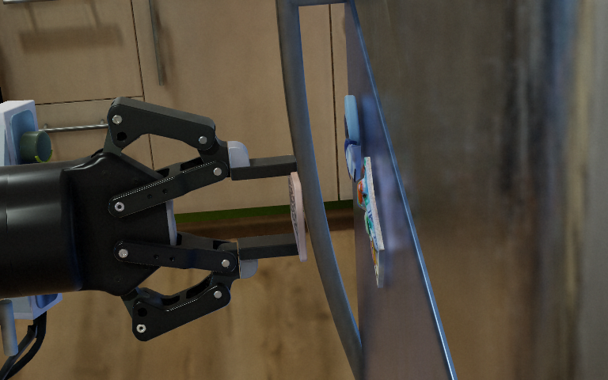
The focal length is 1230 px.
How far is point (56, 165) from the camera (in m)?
0.680
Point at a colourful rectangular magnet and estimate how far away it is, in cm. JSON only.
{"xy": [367, 199], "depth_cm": 89.6}
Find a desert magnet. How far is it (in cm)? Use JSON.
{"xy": [298, 230], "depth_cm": 65.8}
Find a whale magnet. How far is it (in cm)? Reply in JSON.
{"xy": [351, 138], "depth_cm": 99.1}
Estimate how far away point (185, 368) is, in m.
2.507
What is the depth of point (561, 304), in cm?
40.3
